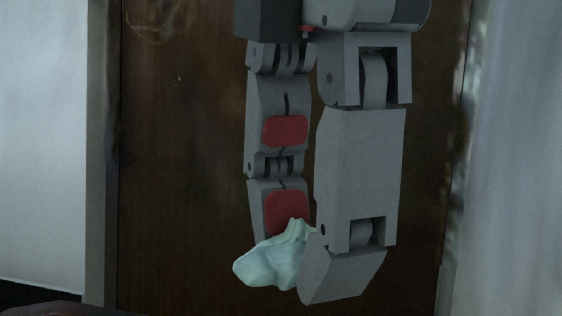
Range to the spot at (x=431, y=181)? Reply in plain English.
=> The camera is separated from the spot at (x=431, y=181) by 1.26 metres.
How distant is the spot at (x=155, y=60) from the spot at (x=347, y=39)? Reply in plain English.
=> A straight line from the spot at (x=347, y=39) to the spot at (x=155, y=60) would be 1.20 metres long.
Is the spot at (x=171, y=146) nearer than 0.6 metres to the camera or not? Answer yes or no.
=> No
is the spot at (x=347, y=39) behind the spot at (x=155, y=60) depth-wise
Answer yes or no.
=> No
Could you check which is nearer to the camera, the spot at (x=336, y=259) or the spot at (x=179, y=75)? Reply in plain English.
=> Of the spot at (x=336, y=259) and the spot at (x=179, y=75), the camera is closer to the spot at (x=336, y=259).
So how far is the spot at (x=179, y=75) from the spot at (x=157, y=273)? Reply in plain English.
=> The spot at (x=179, y=75) and the spot at (x=157, y=273) are 0.51 metres apart.
The spot at (x=431, y=181) from the spot at (x=171, y=146), distance? Reply in plain English.
=> Measured in 3D, the distance from the spot at (x=431, y=181) to the spot at (x=171, y=146) is 0.62 metres.
